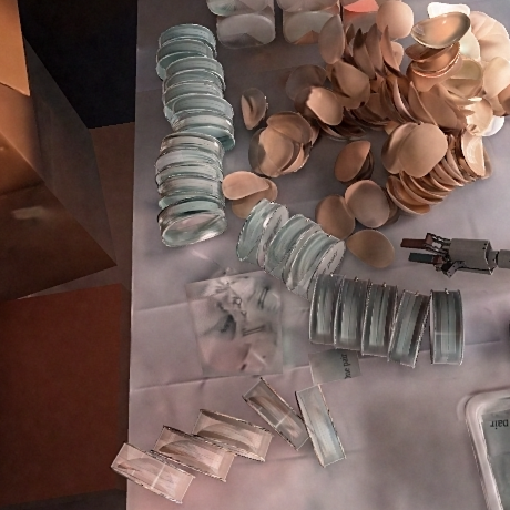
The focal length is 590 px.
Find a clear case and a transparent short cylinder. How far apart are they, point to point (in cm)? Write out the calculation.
Clear case: pixel (449, 318), depth ≈ 123.2 cm
Transparent short cylinder: pixel (220, 459), depth ≈ 116.7 cm
Offset across the image ≈ 53.9 cm
Depth offset = 123.2 - 116.7 = 6.5 cm
Distance = √(offset across the image² + depth offset²) = √(53.9² + 6.5²) = 54.3 cm
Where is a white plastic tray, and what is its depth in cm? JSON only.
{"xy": [507, 399], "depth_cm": 115.2}
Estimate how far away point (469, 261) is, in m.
1.28
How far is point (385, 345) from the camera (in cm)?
124.5
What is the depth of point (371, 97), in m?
1.62
